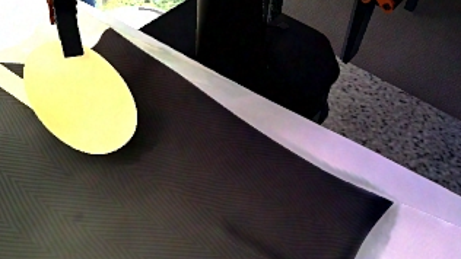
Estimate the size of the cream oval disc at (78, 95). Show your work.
Physical size ≈ 15.2 cm
Opposite edges: (33, 50), (125, 142)
Apparent size = √((125 − 33)² + (142 − 50)²) = 130 px
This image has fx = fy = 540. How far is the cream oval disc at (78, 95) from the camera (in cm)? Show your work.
Distance from the camera = focal length × physical size / apparent size = 540 × 15.2 / 130 = 63.1 cm
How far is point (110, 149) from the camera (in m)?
0.602
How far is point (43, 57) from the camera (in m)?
0.622
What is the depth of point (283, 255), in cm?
55.8
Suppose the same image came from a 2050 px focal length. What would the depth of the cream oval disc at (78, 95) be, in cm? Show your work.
Distance from the camera = focal length × physical size / apparent size = 2050 × 15.2 / 130 = 239.7 cm
